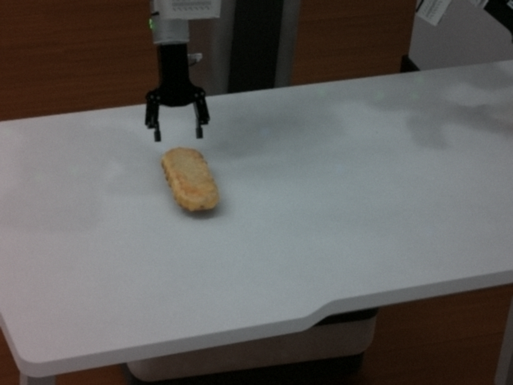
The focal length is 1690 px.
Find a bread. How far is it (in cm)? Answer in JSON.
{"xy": [190, 176], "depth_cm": 253.6}
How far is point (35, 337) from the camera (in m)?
2.24
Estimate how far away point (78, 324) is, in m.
2.27
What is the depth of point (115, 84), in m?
4.29
